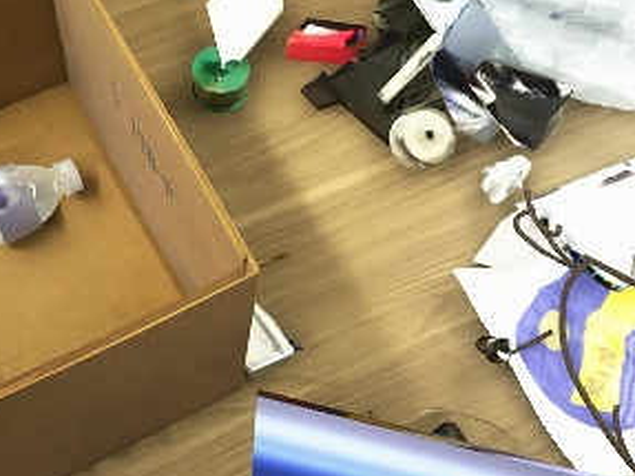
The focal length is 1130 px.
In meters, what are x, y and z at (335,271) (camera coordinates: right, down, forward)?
(0.016, 0.030, 1.047)

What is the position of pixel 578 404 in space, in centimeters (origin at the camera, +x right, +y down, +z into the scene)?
(22.8, 14.5, 100.0)

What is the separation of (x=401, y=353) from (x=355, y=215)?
0.461 feet

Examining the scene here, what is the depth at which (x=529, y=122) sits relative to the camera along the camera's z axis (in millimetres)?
1075

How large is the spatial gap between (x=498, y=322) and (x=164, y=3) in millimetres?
471

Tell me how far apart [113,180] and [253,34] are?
0.192m

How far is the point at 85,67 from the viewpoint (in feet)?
3.207

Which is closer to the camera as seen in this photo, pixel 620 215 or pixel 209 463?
pixel 209 463

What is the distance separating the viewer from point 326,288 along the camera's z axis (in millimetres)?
1039

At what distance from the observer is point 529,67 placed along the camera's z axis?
111.0cm

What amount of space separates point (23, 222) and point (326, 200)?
0.281 meters

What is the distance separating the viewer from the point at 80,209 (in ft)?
3.414

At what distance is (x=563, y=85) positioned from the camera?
1056 millimetres

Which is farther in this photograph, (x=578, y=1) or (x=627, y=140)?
(x=627, y=140)

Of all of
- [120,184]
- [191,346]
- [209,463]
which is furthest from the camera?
[120,184]

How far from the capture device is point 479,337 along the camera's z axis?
1033 mm

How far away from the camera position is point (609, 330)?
1014 millimetres
